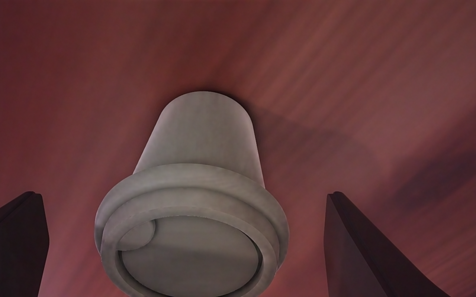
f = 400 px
Operator question: is the point at x=247, y=147 on the right of the gripper? Yes.
Distance of the point at x=176, y=104 from the gripper fingertips? 28 millimeters.
how should u move the fingers to reach the point at x=232, y=103 (side, height, depth) 9 millimeters to the right, then 18 millimeters up, then 23 millimeters forward.
From the wrist camera's point of view, how high or low is the point at x=247, y=147 relative to the gripper's aim? 12 millimeters up.
From the fingertips, how far forward (along the gripper axis) is the point at x=247, y=147? 8 millimeters.
